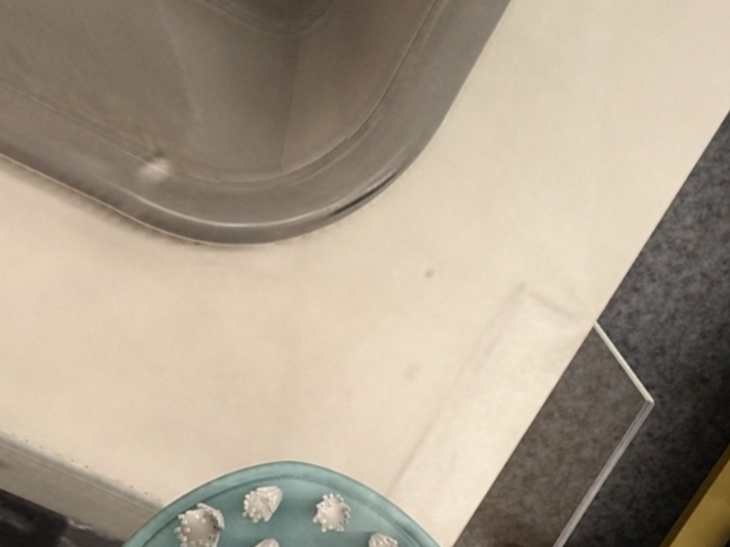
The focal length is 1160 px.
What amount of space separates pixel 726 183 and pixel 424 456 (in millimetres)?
727

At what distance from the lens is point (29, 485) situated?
217mm

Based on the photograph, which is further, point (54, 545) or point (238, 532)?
point (54, 545)

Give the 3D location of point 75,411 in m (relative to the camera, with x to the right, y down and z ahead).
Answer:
(-0.055, 0.026, 0.218)

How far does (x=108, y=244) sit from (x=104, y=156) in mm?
19

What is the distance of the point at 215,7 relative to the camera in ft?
0.842

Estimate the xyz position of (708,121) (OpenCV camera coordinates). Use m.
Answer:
(0.062, -0.027, 0.212)

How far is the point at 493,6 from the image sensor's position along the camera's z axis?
19.6 centimetres

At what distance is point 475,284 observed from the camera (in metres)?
0.218

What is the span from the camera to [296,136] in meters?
0.215

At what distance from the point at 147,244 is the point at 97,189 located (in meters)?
0.015

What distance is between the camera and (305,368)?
0.721 feet

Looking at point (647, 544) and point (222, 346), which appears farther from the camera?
point (647, 544)

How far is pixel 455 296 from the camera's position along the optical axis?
218 mm

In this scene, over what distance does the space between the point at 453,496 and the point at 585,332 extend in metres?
0.042

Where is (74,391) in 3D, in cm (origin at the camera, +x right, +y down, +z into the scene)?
(-5.4, 2.2, 21.7)

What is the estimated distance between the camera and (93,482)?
8.67 inches

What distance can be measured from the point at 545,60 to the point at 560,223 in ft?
0.100

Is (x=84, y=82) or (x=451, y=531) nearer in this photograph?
(x=84, y=82)

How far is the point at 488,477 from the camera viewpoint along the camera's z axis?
23.1 cm

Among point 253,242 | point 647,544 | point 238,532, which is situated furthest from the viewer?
point 647,544

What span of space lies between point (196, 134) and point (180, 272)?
26mm

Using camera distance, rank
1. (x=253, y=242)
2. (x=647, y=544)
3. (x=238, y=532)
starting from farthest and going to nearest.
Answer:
(x=647, y=544), (x=253, y=242), (x=238, y=532)
